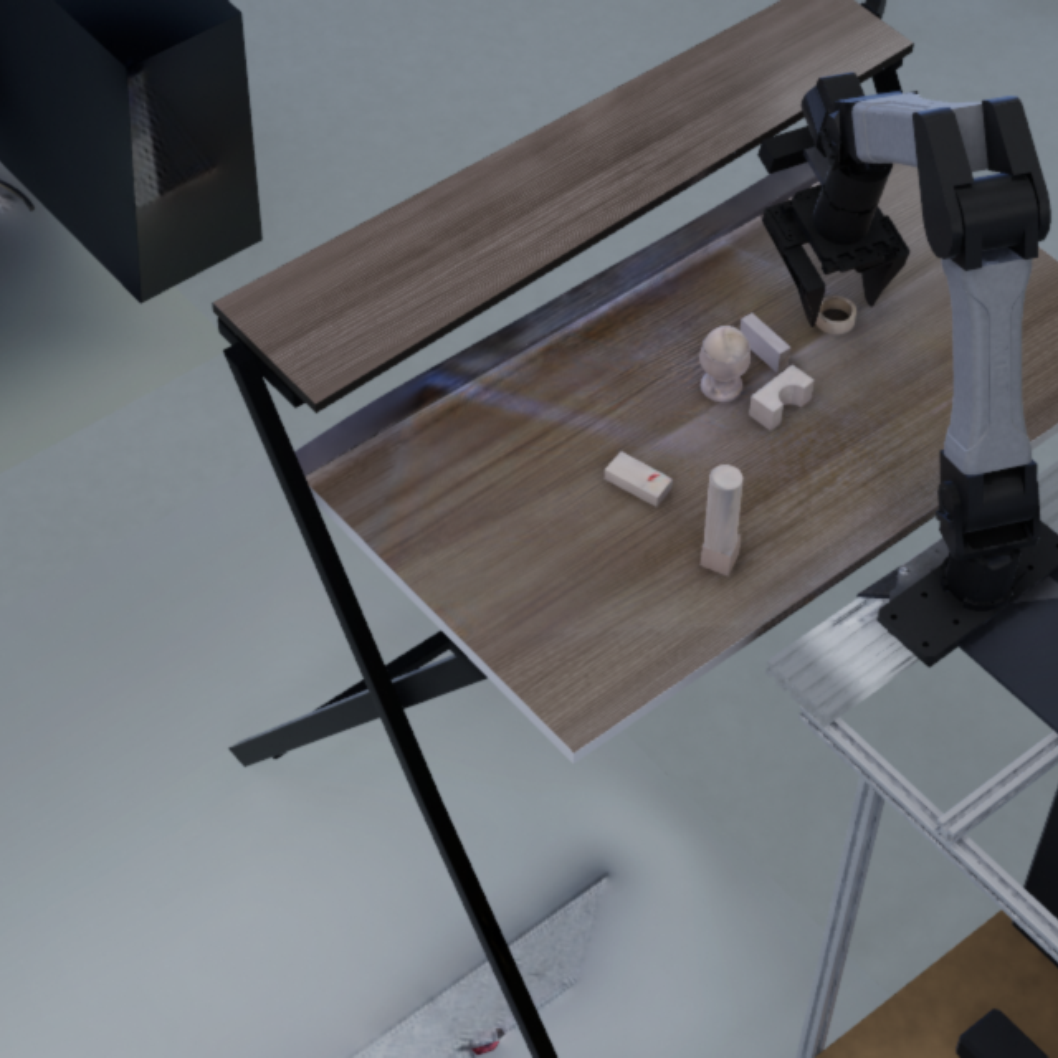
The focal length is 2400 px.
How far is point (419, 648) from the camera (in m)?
2.94
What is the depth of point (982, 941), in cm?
263.8
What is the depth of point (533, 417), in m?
2.37
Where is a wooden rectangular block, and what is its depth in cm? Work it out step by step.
Location: (633, 480)
Edge pixels: (610, 463), (666, 494)
Apparent size = sqrt((666 - 610)**2 + (494 - 463)**2) = 64 px
Physical size ~ 6.3 cm
Distance from the camera = focal length * physical size / apparent size = 2400 * 6.3 / 64 = 236.2 cm
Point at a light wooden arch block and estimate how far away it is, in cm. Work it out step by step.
Location: (774, 399)
Edge pixels: (754, 419), (808, 376)
Apparent size = sqrt((808 - 754)**2 + (419 - 376)**2) = 69 px
Physical size ~ 6.8 cm
Distance from the camera = focal length * physical size / apparent size = 2400 * 6.8 / 69 = 236.5 cm
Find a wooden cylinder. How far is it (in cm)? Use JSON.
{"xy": [718, 503], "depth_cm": 217.7}
